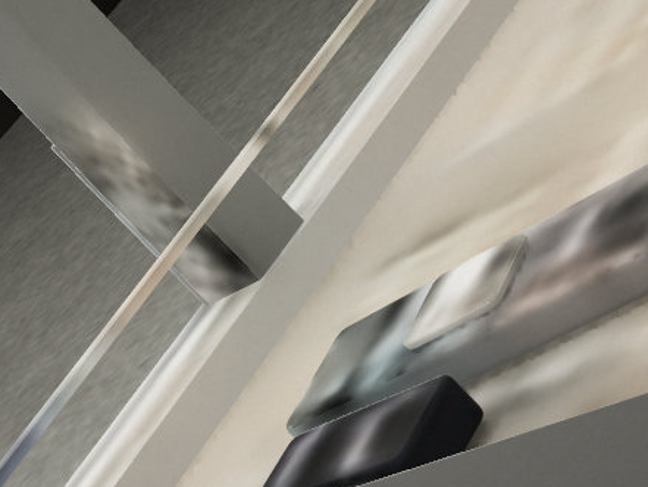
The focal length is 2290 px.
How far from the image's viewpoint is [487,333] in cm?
84.0

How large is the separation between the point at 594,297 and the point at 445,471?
0.109 meters

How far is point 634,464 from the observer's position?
2.145ft

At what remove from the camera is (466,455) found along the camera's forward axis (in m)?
0.737

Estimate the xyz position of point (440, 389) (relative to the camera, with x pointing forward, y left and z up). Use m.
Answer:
(0.812, -0.041, -0.052)

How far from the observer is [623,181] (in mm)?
851

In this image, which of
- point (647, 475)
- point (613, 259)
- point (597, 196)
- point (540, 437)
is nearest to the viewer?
point (647, 475)

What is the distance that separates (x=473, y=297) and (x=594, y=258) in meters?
0.058

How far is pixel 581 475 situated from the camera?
67.1 centimetres

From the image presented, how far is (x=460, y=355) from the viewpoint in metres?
0.850

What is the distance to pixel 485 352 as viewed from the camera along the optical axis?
845mm

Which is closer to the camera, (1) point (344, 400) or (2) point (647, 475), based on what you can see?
(2) point (647, 475)

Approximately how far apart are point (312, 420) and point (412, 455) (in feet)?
0.349

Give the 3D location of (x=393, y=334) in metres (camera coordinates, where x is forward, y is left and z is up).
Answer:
(0.897, -0.027, -0.036)

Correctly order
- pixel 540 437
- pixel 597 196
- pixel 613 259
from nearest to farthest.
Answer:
1. pixel 540 437
2. pixel 613 259
3. pixel 597 196

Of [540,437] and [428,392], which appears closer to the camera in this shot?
[540,437]

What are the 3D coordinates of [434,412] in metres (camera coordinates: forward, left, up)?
(0.806, -0.039, -0.060)

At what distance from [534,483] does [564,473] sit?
0.50 inches

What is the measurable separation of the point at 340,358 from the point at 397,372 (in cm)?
5.5

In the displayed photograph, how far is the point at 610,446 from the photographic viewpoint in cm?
67.2

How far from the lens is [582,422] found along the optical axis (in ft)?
2.286

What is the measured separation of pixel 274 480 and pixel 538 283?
124 mm
